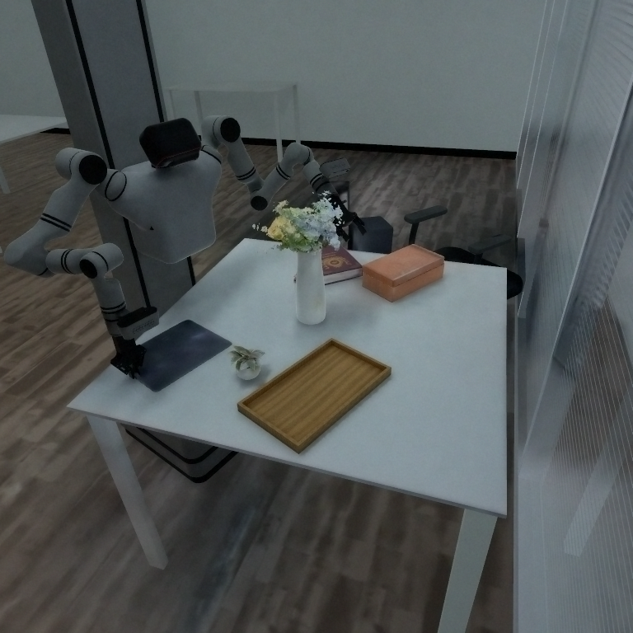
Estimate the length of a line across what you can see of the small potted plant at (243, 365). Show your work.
True size ~ 7.4 cm
Edges: (241, 378), (246, 349)
Apparent size = sqrt((246 - 241)**2 + (378 - 349)**2) = 29 px
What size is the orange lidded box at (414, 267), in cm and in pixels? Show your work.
True size ~ 27.6 cm
Edges: (366, 288), (442, 256)
Apparent size = sqrt((442 - 366)**2 + (288 - 256)**2) = 82 px
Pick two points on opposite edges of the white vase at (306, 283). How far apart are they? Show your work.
True size ~ 8.0 cm
Edges: (296, 283), (323, 283)
Apparent size = 323 - 296 = 27 px
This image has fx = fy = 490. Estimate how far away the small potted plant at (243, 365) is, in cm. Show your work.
Depth = focal length * true size / apparent size = 490 * 7.4 / 29 = 125.0 cm
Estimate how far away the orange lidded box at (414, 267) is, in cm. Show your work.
Depth = focal length * true size / apparent size = 490 * 27.6 / 82 = 164.9 cm
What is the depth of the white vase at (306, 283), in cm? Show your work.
Depth = focal length * true size / apparent size = 490 * 8.0 / 27 = 145.2 cm
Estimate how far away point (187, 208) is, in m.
1.394
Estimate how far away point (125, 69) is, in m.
1.310
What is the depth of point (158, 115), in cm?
143.0
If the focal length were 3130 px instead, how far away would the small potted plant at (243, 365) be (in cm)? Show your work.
Depth = focal length * true size / apparent size = 3130 * 7.4 / 29 = 798.7 cm
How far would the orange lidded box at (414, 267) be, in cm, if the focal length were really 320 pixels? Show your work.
Depth = focal length * true size / apparent size = 320 * 27.6 / 82 = 107.7 cm
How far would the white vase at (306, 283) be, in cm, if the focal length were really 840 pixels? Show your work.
Depth = focal length * true size / apparent size = 840 * 8.0 / 27 = 248.9 cm
